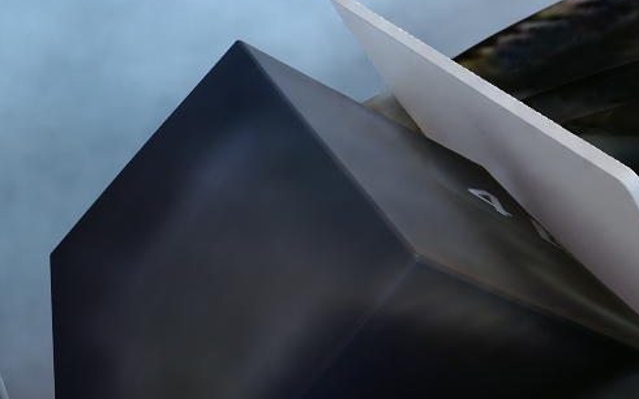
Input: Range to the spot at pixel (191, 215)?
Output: 325 millimeters
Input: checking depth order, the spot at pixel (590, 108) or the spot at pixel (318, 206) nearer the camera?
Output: The spot at pixel (318, 206)
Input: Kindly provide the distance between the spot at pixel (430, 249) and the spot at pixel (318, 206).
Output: 36 millimeters
